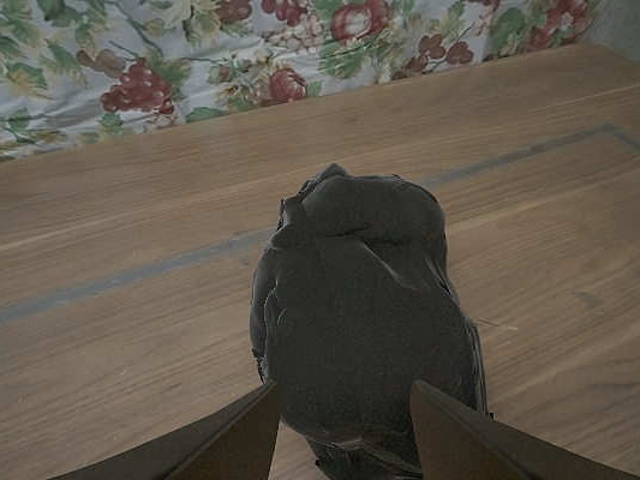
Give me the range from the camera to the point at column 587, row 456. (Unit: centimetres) 26.3 cm
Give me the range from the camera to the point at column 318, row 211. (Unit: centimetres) 26.6 cm
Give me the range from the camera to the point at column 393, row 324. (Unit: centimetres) 20.5 cm
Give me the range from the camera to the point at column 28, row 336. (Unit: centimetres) 35.6 cm
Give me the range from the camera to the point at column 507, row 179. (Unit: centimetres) 45.9 cm
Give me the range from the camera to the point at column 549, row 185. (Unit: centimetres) 44.9 cm
